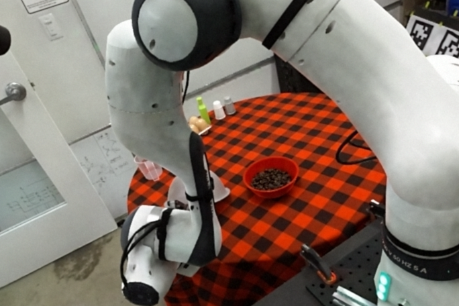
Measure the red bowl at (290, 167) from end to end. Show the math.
Actual span ≈ 15.8 cm
Endpoints: (243, 177), (297, 177)
Span in pixels = 297 - 243 = 54 px
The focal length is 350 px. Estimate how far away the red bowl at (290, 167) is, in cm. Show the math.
Distance = focal length · actual span / span in pixels = 350 · 15.8 / 54 = 102.4 cm
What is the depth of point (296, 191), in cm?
101.1
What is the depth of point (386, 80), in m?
0.372
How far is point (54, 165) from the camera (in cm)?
191.7
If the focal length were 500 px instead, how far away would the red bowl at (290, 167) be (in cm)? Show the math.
Distance = focal length · actual span / span in pixels = 500 · 15.8 / 54 = 146.3 cm
